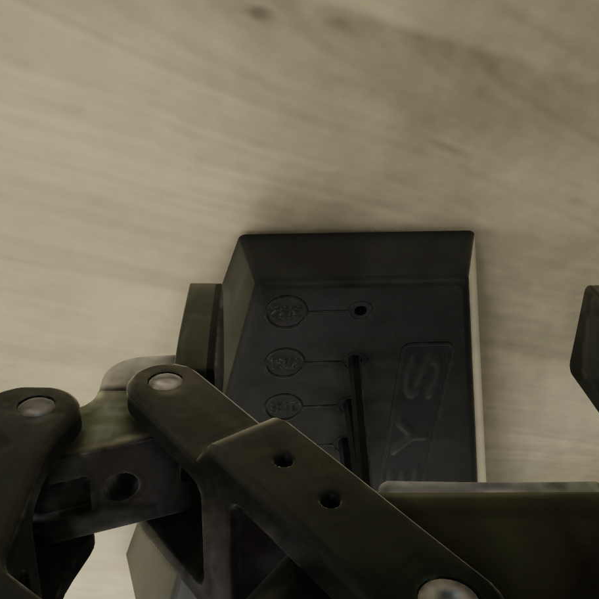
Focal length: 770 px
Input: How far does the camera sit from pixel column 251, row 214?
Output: approx. 18 centimeters
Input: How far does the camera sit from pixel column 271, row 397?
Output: approx. 20 centimeters
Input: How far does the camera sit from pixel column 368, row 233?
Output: approx. 18 centimeters
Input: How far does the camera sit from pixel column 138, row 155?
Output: approx. 16 centimeters
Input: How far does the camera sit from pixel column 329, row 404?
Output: approx. 20 centimeters
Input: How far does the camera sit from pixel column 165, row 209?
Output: approx. 17 centimeters
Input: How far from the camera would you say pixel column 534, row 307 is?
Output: approx. 21 centimeters
